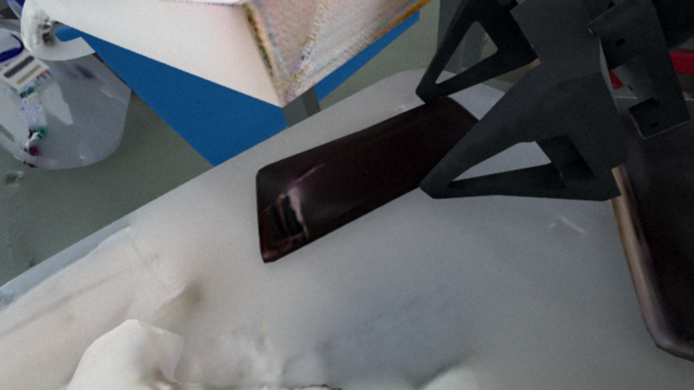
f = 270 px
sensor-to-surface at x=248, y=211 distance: 175 mm
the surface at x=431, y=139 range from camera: 177 mm
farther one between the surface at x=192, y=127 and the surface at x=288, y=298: the surface at x=192, y=127
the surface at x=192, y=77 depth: 597 mm
